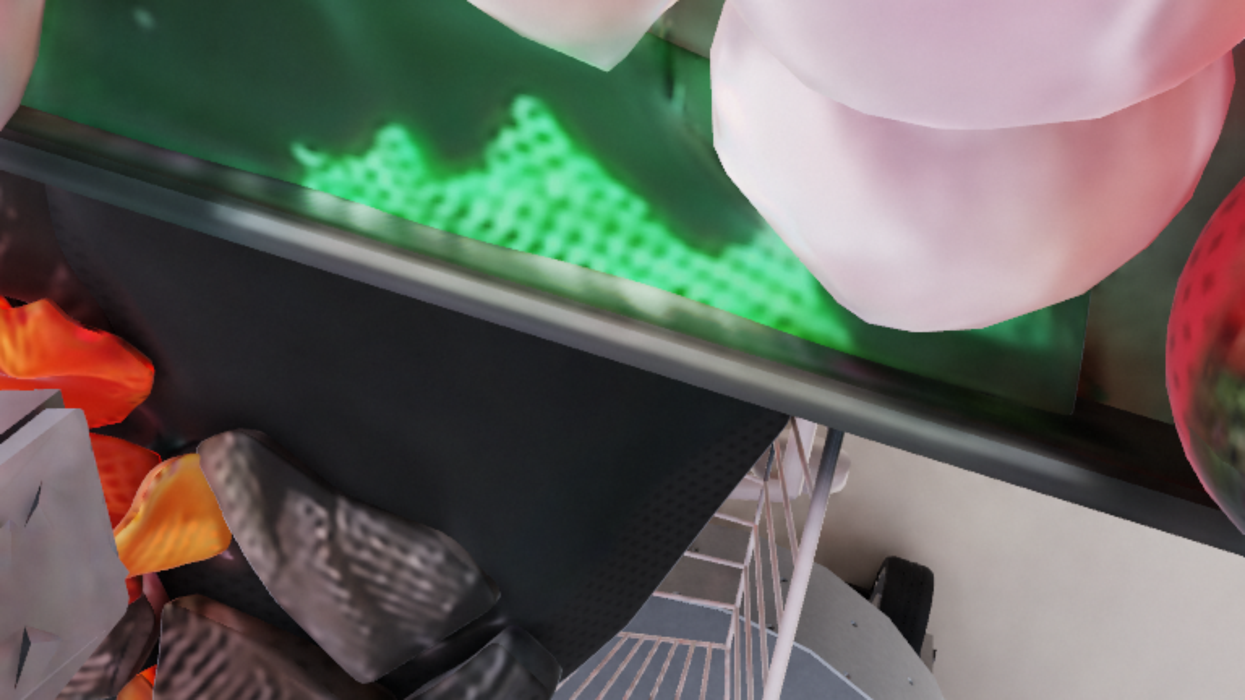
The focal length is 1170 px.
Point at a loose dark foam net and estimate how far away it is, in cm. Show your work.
Pixel: (417, 595)
Opposite edges: (225, 431), (437, 643)
Size in pixels = √((437 − 225)² + (643 − 431)²) = 300 px
Actual size ≈ 13.1 cm
Depth = focal length × actual size ÷ size in pixels = 1170 × 13.1 ÷ 300 = 51.1 cm
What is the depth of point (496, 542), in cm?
50.1
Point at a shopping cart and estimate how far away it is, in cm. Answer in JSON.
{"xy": [798, 470], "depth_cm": 105.5}
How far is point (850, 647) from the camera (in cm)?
92.9
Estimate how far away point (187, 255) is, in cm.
46.8
